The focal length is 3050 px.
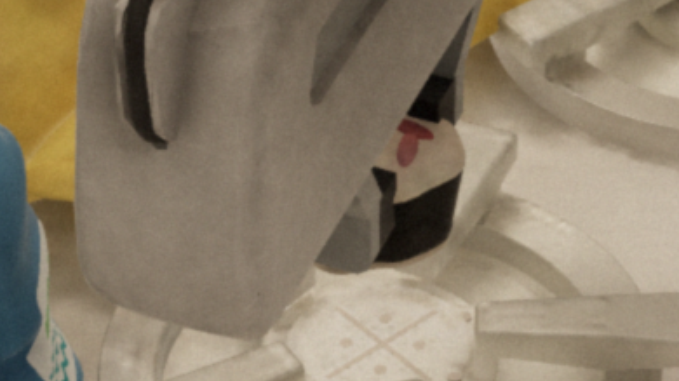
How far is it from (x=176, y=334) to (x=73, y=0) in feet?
0.310

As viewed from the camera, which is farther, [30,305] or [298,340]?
[298,340]

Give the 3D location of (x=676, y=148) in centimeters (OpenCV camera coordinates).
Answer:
(8.4, -1.0, 76.1)

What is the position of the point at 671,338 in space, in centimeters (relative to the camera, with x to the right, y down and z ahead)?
(7.4, 3.3, 68.0)

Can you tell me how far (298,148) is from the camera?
21.14 inches

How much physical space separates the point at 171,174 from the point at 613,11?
272 mm

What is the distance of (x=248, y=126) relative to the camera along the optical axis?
0.514 m

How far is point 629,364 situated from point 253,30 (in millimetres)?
205

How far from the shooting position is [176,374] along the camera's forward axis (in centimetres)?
71.0

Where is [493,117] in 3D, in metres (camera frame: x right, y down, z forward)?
(0.039, -0.019, 0.779)

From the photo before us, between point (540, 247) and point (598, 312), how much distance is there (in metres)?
0.043

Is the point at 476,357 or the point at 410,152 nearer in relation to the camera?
the point at 410,152

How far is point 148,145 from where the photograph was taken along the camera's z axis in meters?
0.523

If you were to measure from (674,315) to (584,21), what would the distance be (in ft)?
0.362

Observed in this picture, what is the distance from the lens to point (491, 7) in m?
0.771

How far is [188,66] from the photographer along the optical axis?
51.3cm

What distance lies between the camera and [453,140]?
643 millimetres

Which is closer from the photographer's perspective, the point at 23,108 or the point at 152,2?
the point at 152,2

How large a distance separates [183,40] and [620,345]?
20.3cm

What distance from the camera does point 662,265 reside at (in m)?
0.734

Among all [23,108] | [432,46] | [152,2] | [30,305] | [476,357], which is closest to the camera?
[152,2]

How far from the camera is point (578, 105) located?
76.9 cm

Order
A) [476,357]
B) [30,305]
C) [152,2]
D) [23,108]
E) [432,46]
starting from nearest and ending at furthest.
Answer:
[152,2]
[432,46]
[30,305]
[476,357]
[23,108]
